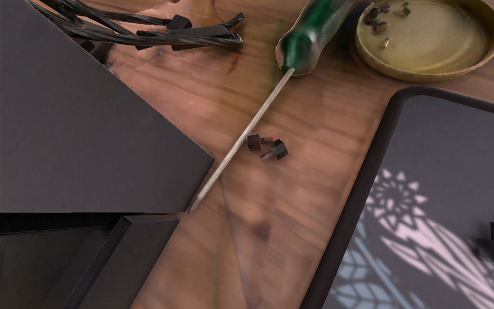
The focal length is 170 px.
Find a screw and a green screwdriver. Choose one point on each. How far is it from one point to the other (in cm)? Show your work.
Screw: pixel (253, 145), depth ~ 9.3 cm
Green screwdriver: pixel (314, 28), depth ~ 9.7 cm
Gap in the image plane ~ 7.6 cm
Depth gap = 9.7 - 9.3 = 0.4 cm
Total distance = sqrt(gap in the image plane**2 + depth gap**2) = sqrt(7.6**2 + 0.4**2) = 7.6 cm
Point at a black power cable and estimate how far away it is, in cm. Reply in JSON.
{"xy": [174, 35], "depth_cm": 11.1}
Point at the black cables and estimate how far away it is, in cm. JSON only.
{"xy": [154, 21], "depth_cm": 14.3}
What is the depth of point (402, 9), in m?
0.106
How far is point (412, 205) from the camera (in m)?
0.076
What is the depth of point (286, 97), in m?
0.109
